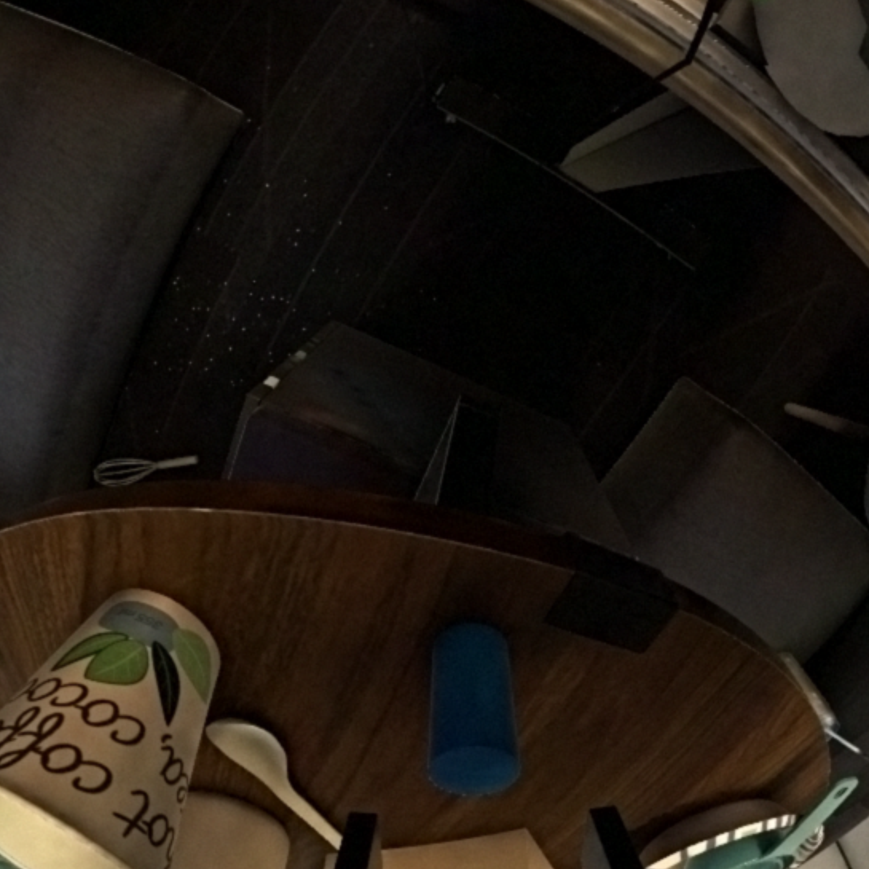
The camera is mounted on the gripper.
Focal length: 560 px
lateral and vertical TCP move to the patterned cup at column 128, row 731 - Left: 11.1 cm / up: 0.8 cm.
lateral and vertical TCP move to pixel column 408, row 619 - Left: 2.4 cm / up: 3.0 cm.
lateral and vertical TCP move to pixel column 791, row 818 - Right: 18.9 cm / down: 12.0 cm.
